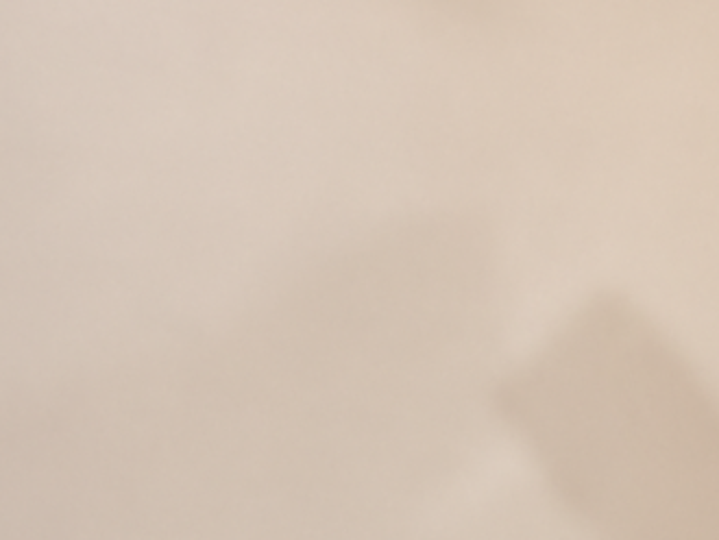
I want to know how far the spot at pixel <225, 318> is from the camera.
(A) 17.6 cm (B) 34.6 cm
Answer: (A) 17.6 cm
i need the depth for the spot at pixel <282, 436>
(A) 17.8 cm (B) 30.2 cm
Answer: (A) 17.8 cm
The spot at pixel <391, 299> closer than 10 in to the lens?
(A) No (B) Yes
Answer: (B) Yes
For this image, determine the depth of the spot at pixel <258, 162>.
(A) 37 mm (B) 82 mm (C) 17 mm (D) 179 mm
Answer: (D) 179 mm
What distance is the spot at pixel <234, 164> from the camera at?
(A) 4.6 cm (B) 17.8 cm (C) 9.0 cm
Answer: (B) 17.8 cm
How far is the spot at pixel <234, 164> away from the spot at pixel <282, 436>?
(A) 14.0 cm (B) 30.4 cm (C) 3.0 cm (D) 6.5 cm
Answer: (C) 3.0 cm
